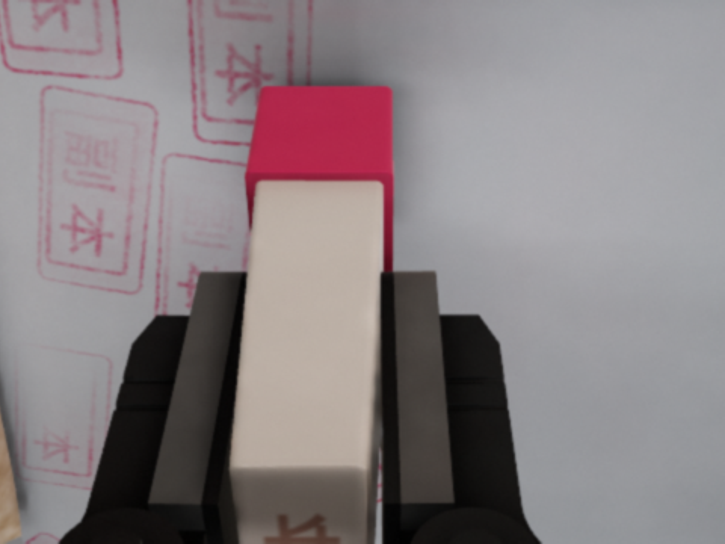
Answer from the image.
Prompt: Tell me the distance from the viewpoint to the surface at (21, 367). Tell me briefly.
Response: About 203 mm.

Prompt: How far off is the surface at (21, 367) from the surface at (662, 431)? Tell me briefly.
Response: Around 119 mm, point to point.

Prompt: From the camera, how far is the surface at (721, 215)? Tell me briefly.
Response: 176 mm from the camera.

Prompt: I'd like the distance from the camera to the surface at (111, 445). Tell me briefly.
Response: Its depth is about 115 mm.

